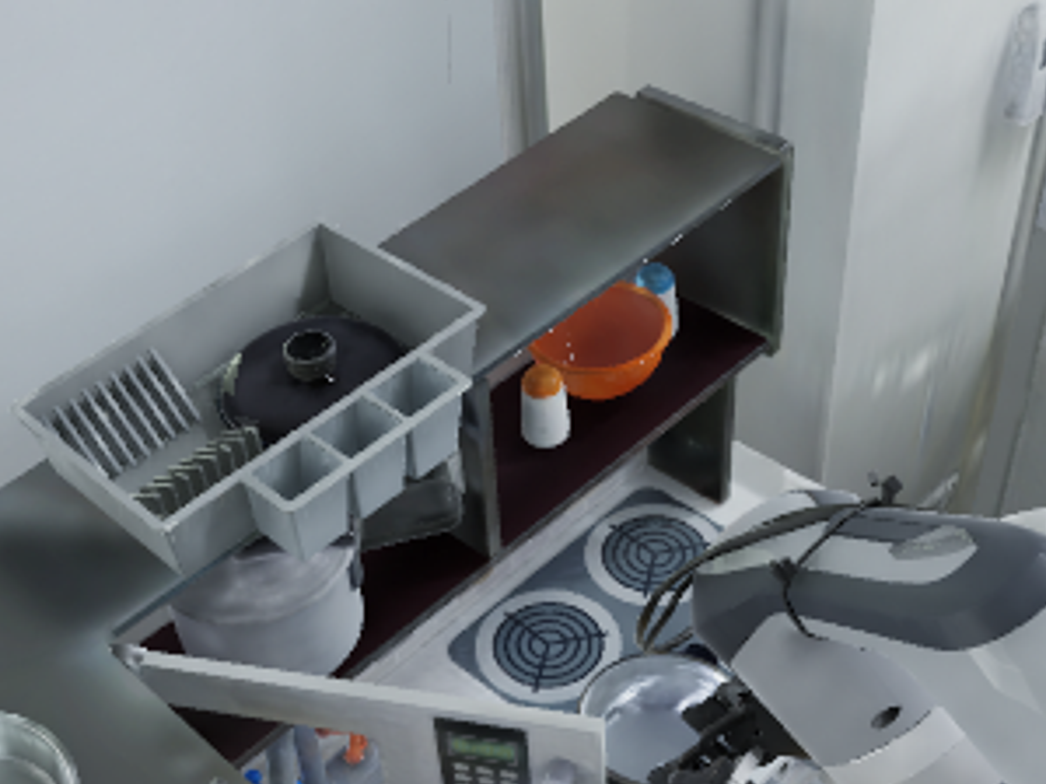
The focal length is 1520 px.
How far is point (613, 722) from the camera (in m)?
1.165
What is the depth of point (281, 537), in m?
0.814
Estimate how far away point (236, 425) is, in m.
0.887
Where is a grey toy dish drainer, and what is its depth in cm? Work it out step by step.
Pixel: (96, 439)
Edges: (106, 514), (465, 295)
Span in pixels = √((465 - 106)² + (514 - 295)²) = 421 px
Actual span ≈ 24.1 cm
Distance from the camera = focal length · actual span / span in pixels = 1520 · 24.1 / 421 = 87.0 cm
